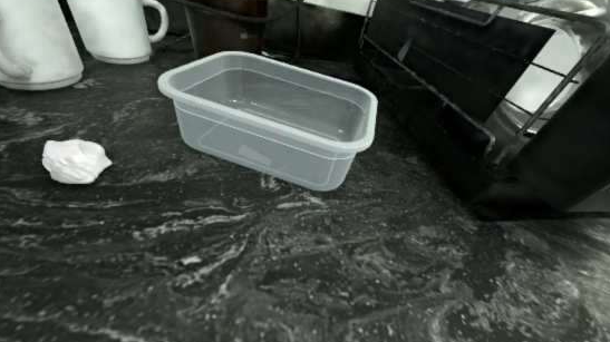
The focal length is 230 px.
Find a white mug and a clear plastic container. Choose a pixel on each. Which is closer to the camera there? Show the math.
White mug: pixel (103, 2), depth ~ 27.7 cm
Clear plastic container: pixel (255, 134), depth ~ 18.3 cm
Depths: 18.3 < 27.7
Closer to the camera: clear plastic container
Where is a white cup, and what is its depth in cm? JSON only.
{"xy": [6, 32], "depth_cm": 20.7}
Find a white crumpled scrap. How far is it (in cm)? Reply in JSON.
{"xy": [61, 156], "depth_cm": 16.7}
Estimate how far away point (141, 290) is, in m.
0.129
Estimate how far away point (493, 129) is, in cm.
38.2
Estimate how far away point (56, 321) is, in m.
0.113
